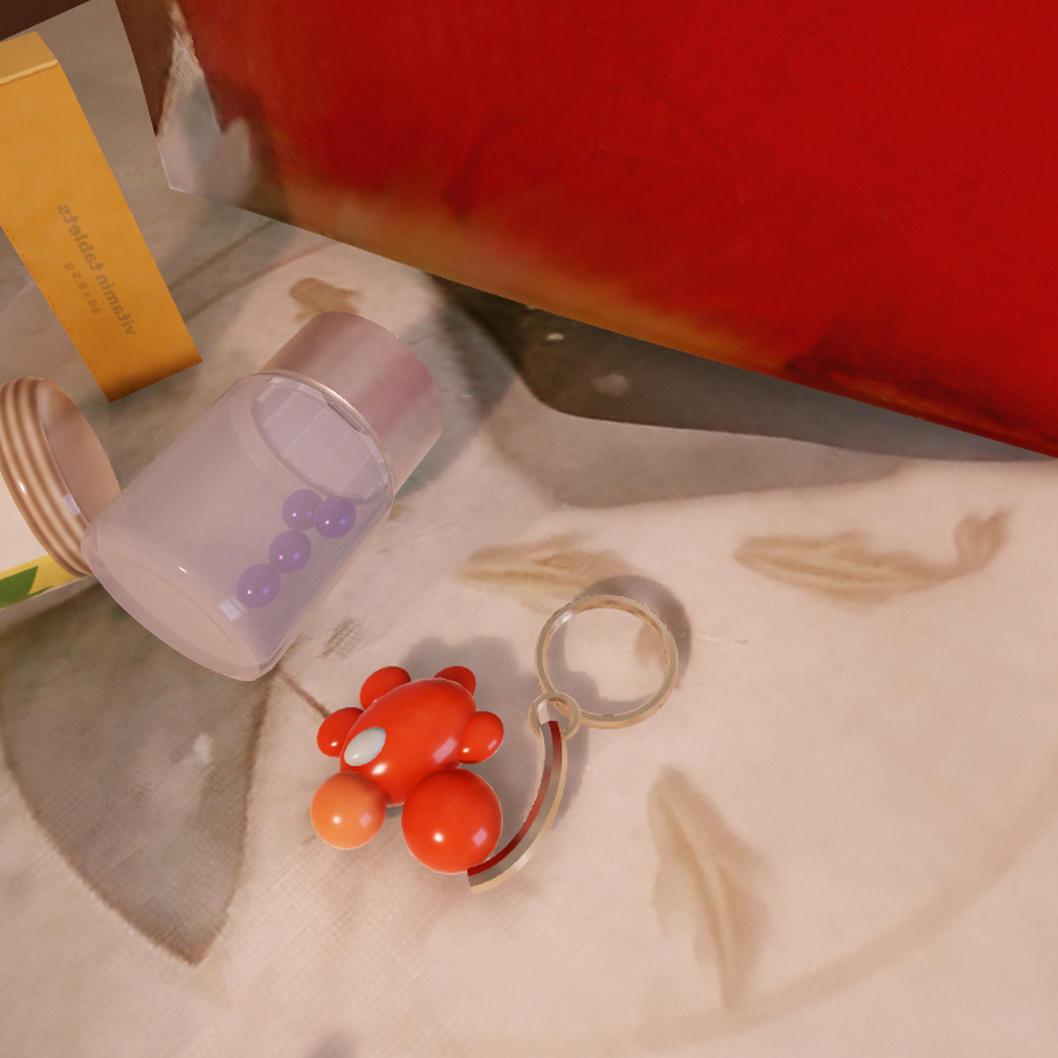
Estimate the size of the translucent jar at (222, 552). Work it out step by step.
True span: about 5.7 cm
Edges: (147, 628), (356, 420)
Span in the image = sqrt((356 - 147)^2 + (628 - 420)^2) = 295 px
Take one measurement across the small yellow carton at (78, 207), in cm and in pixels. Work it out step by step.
True span: about 2.8 cm
Edges: (9, 241), (118, 188)
Span in the image = sqrt((118 - 9)^2 + (241 - 188)^2) = 121 px
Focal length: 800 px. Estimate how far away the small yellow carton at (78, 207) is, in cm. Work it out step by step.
Distance from the camera = focal length * true span / span in the image = 800 * 2.8 / 121 = 18.5 cm
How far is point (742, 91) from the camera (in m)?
0.15
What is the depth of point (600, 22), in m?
0.16
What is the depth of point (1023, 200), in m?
0.13
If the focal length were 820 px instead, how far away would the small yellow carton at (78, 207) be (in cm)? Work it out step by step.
Distance from the camera = focal length * true span / span in the image = 820 * 2.8 / 121 = 19.0 cm
